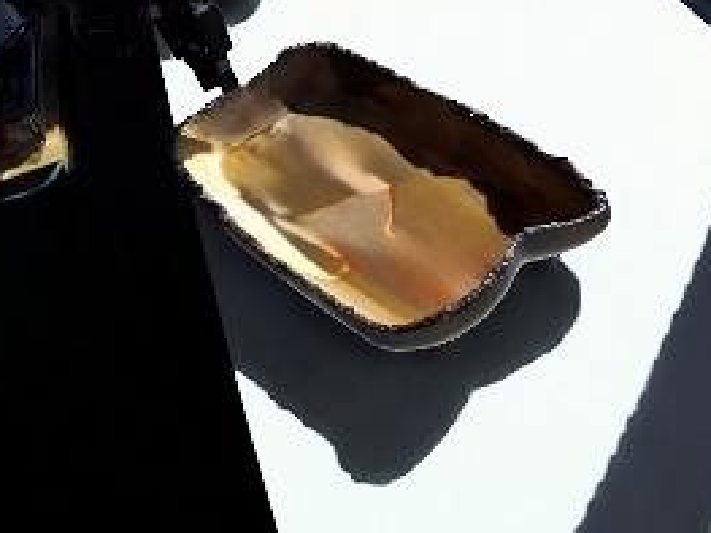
<question>Which is the closer of the two, the spot at (4, 22) or the wooden tray seen at (317, 125)?</question>
<answer>the wooden tray seen at (317, 125)</answer>
<question>Which is the closer of the two, the spot at (652, 485) or the spot at (487, 231)?</question>
<answer>the spot at (652, 485)</answer>
<question>Which is the closer of the two, the spot at (274, 485) or the spot at (163, 312)?</question>
<answer>the spot at (274, 485)</answer>
<question>Looking at this photo, what's the depth of the spot at (271, 458) (centimeters)? A rough figure will do.</question>
<answer>approx. 70 centimeters</answer>
<question>Determine the distance from the spot at (163, 312) to the wooden tray seen at (317, 125). [centimeters] A rough figure will do.</question>
<answer>approx. 99 centimeters</answer>
